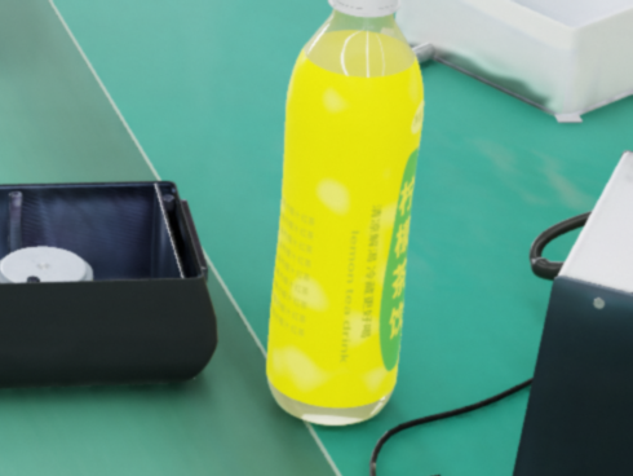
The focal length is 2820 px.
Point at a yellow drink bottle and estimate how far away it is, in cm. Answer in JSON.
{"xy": [349, 217], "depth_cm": 123.0}
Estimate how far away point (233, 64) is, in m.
1.628
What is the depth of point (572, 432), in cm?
114.1
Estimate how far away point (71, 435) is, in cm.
128.0
